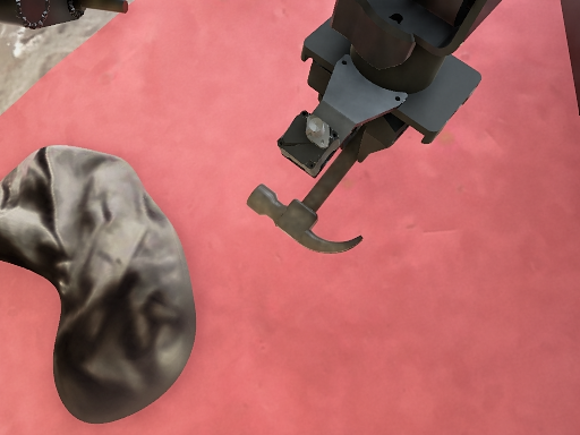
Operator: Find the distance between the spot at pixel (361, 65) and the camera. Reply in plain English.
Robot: That's 334 mm.
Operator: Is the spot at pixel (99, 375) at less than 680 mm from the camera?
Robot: Yep
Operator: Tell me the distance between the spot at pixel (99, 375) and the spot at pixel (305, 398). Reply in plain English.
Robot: Estimated: 169 mm.
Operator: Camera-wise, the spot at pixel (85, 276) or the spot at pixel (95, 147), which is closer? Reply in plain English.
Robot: The nearer one is the spot at pixel (85, 276).
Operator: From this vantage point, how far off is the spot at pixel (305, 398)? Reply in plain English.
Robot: 459 mm, roughly.
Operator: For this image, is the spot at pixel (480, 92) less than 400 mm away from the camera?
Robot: Nope
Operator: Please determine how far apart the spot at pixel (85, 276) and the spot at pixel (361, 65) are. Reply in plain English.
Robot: 276 mm or so.
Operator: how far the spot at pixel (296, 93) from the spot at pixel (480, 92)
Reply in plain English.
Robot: Estimated: 166 mm.
